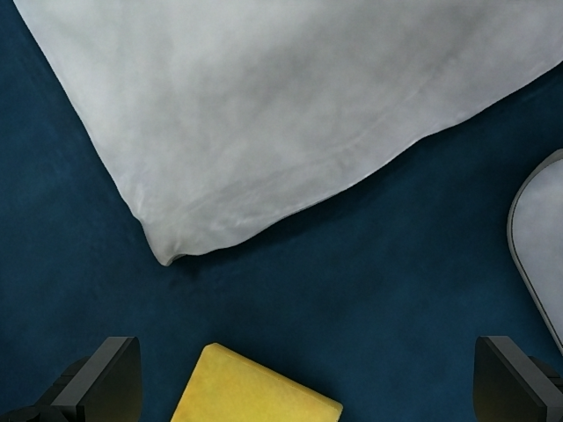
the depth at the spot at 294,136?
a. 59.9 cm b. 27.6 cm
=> b. 27.6 cm
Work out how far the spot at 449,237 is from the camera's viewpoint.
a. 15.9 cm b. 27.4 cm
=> b. 27.4 cm
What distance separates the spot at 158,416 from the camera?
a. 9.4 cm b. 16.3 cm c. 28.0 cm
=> c. 28.0 cm
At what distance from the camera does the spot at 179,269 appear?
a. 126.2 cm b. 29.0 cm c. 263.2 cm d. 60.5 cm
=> b. 29.0 cm
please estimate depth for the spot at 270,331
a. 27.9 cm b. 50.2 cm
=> a. 27.9 cm
